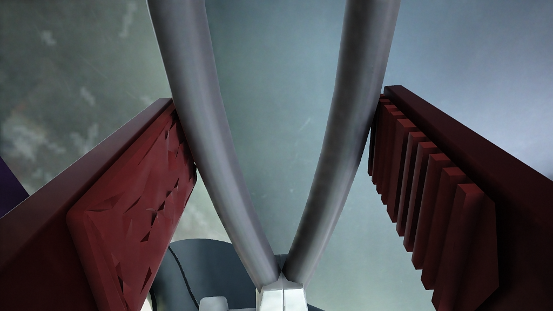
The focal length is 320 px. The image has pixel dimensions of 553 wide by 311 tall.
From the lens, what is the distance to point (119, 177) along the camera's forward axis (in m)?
0.04

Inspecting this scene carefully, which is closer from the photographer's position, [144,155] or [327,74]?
[144,155]

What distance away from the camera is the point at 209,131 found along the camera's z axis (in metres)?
0.07

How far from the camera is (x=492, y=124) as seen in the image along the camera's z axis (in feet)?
1.21

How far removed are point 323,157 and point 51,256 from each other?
55mm

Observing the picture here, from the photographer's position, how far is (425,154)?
0.157ft

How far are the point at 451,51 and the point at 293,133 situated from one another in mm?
181

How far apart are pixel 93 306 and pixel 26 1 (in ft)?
1.06

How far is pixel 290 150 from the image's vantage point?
390 millimetres

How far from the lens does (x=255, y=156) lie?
15.57 inches

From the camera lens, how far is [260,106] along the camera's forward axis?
0.36m

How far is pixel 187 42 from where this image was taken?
56mm

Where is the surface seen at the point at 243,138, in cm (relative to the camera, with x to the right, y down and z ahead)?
(-3.9, -2.0, 38.1)

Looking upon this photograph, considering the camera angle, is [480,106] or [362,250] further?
[362,250]

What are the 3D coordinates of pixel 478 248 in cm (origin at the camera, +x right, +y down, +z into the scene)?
(2.4, 1.1, 3.8)

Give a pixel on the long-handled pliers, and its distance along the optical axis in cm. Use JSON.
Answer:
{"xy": [346, 127], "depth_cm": 6.8}

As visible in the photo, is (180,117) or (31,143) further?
(31,143)

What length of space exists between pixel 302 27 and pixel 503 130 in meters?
0.26
